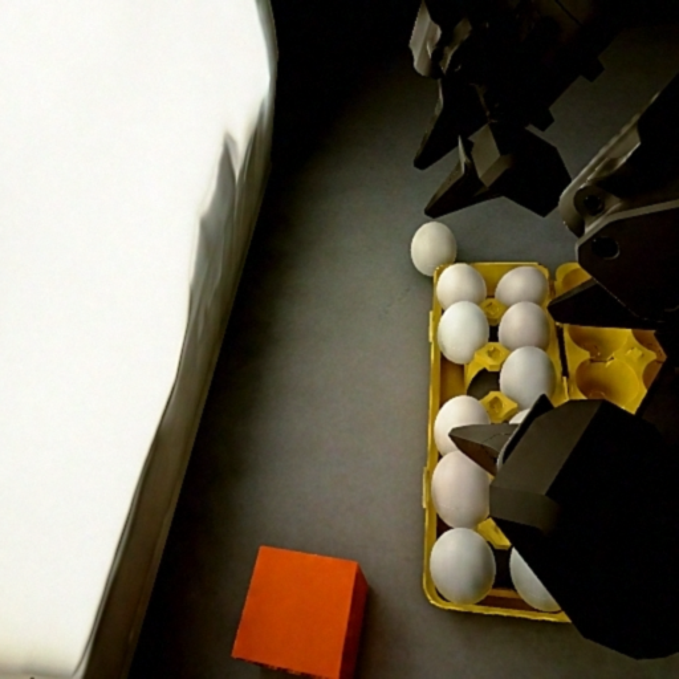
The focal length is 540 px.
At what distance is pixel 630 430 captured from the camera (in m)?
0.135

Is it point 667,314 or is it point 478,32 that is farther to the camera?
point 478,32

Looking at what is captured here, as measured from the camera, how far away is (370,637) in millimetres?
337

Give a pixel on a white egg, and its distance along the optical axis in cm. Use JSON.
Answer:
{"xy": [467, 556], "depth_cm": 30.4}

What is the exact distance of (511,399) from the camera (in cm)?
38.6

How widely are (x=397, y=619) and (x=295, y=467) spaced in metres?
0.128

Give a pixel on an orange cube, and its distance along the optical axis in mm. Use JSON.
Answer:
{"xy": [292, 630], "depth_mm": 294}

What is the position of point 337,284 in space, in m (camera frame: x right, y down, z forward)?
(-0.002, -0.053, 0.514)

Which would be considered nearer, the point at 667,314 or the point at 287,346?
the point at 667,314

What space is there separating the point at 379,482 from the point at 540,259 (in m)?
0.257

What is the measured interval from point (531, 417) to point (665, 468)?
3.6cm

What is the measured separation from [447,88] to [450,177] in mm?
77

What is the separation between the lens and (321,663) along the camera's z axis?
0.283 metres

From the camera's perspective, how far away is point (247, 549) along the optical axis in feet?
1.246

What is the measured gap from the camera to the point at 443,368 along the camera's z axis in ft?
1.443

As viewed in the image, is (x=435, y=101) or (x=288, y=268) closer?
(x=288, y=268)

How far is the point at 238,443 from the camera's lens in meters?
0.430

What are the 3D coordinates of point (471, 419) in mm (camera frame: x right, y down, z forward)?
(87, 53, 354)

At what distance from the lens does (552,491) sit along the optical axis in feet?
0.418
